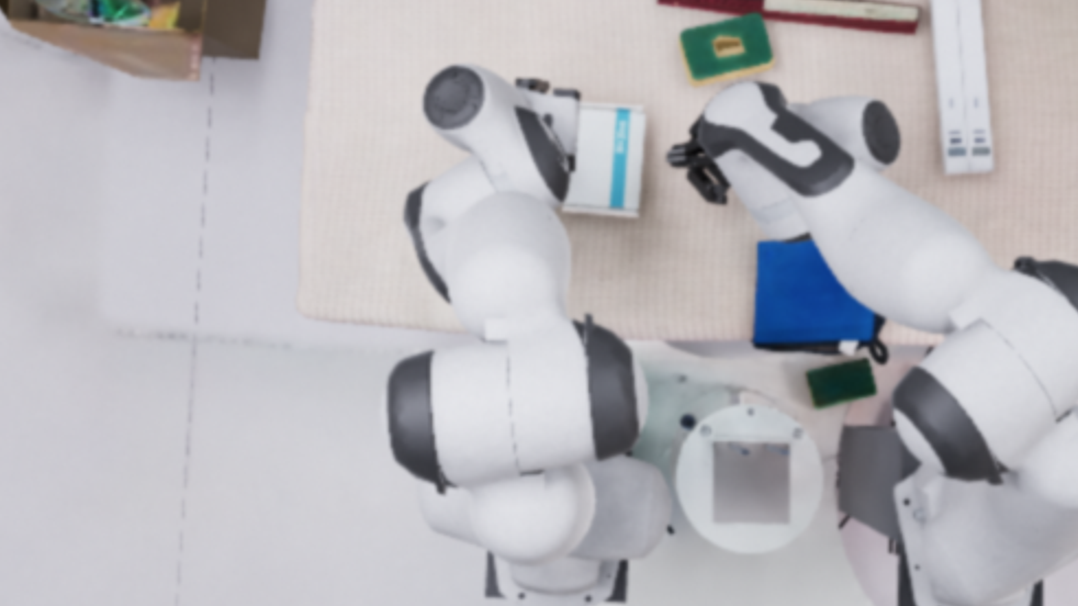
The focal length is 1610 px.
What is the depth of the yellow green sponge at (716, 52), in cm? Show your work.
Physical span ~ 11.0 cm
Edges: (683, 60), (768, 40)
Span in the image = sqrt((768 - 683)**2 + (60 - 40)**2) = 87 px
Depth = focal length * physical span / span in the image = 1610 * 11.0 / 87 = 203.6 cm
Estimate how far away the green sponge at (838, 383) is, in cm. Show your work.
Physical span ~ 10.4 cm
Edges: (810, 391), (873, 375)
Span in the image = sqrt((873 - 810)**2 + (391 - 375)**2) = 65 px
Depth = focal length * physical span / span in the image = 1610 * 10.4 / 65 = 257.6 cm
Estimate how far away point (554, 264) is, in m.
1.363
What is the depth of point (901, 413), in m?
1.352
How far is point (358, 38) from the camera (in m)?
2.066
